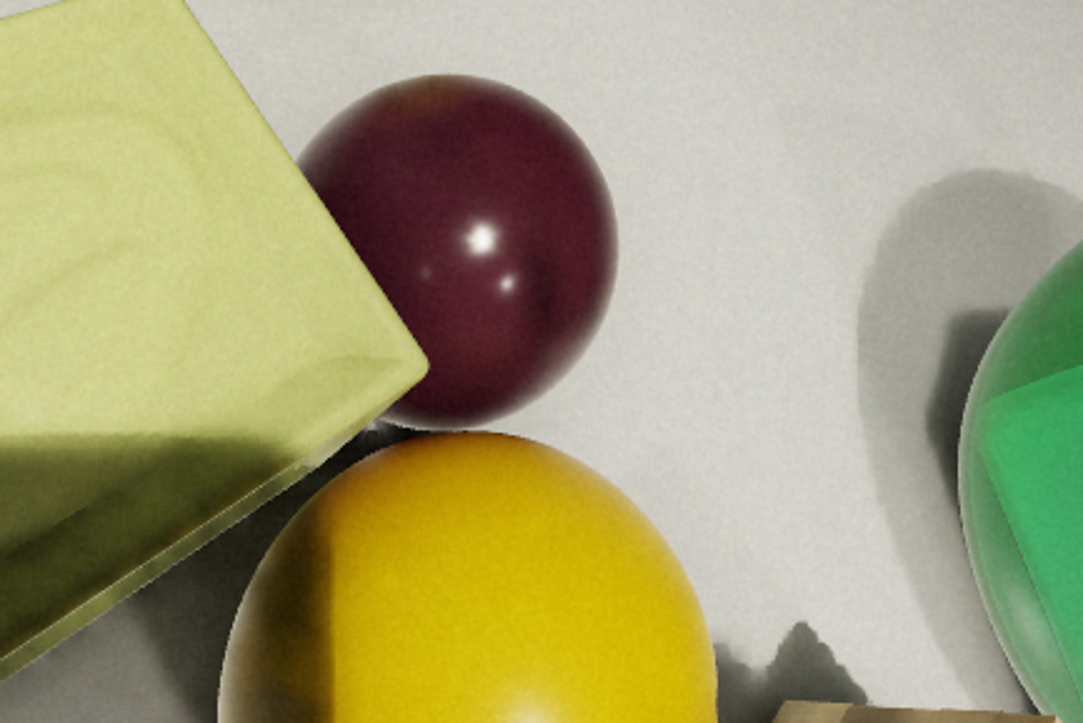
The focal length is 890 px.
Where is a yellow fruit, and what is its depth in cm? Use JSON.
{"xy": [488, 651], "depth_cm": 8.4}
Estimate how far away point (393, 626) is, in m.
0.09
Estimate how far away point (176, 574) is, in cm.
12.6
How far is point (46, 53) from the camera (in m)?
0.09
